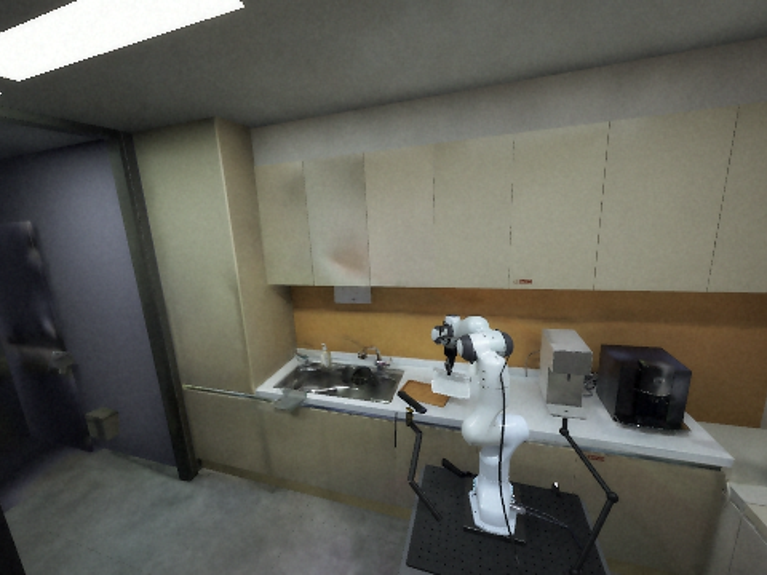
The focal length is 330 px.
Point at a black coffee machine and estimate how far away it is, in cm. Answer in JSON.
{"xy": [644, 376], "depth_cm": 161.7}
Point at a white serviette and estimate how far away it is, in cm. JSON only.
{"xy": [456, 387], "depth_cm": 192.1}
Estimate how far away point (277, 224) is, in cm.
229.3
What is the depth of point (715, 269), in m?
1.57
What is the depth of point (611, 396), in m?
1.77
